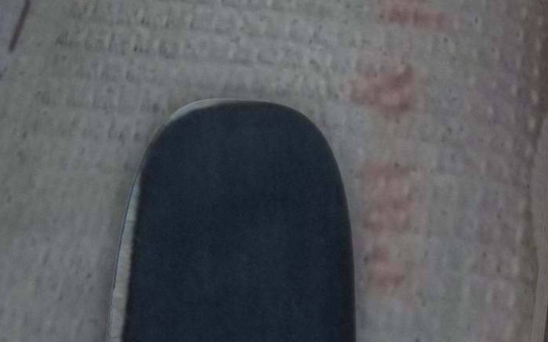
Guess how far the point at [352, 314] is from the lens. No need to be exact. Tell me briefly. Close to 23 cm.
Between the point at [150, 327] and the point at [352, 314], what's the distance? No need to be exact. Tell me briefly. Just about 5 cm.
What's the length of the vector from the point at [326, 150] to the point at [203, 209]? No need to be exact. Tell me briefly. The distance is about 4 cm.
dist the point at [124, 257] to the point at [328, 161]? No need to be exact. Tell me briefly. Around 6 cm.
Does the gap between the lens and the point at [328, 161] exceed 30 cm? no
